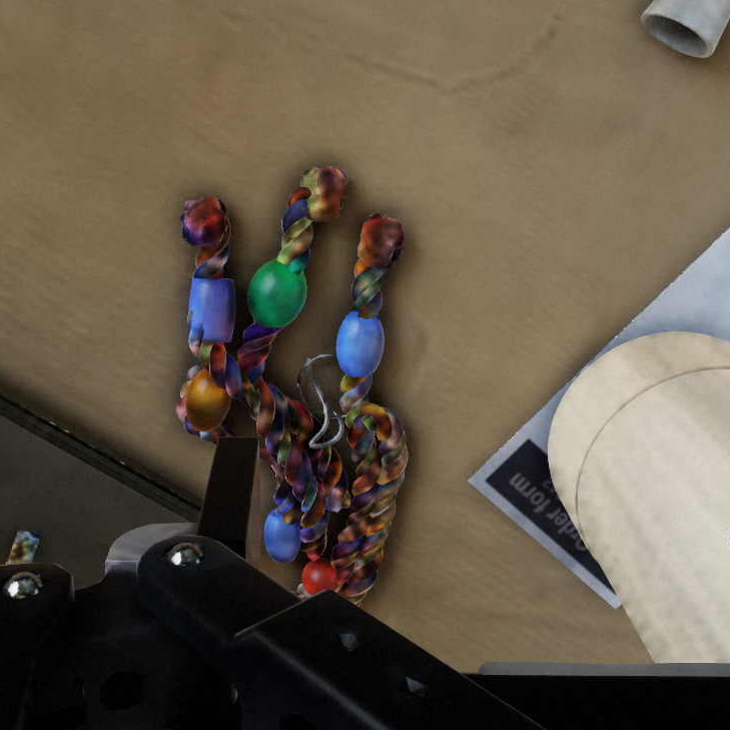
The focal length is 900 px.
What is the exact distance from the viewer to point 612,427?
0.312 meters

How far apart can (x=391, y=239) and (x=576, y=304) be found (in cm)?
8.0

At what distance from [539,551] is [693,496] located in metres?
0.137

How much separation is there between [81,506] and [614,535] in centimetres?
19.5

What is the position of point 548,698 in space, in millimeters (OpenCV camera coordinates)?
(19, 34, 94)

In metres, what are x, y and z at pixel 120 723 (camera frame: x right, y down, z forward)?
(-0.030, 0.044, 0.110)

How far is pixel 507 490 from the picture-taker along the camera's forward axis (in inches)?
14.66

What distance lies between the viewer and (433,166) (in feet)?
1.076

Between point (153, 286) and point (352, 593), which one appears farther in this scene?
point (352, 593)

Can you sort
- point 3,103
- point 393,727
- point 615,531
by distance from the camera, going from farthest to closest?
point 3,103
point 615,531
point 393,727

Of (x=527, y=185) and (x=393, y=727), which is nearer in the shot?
(x=393, y=727)

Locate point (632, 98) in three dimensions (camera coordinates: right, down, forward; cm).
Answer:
(9.6, -9.5, 32.4)

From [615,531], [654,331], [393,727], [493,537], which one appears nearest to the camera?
[393,727]

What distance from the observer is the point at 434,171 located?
0.329 metres

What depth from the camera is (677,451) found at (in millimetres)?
276

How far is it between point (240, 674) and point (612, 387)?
0.253 m

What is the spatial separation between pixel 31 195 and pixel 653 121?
0.743 ft

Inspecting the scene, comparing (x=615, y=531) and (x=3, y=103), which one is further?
(x=3, y=103)

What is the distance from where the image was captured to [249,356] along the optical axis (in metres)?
0.333

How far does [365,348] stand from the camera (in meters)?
0.331

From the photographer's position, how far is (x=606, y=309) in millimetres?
351

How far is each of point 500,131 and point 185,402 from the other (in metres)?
0.153

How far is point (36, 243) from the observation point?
12.90 inches
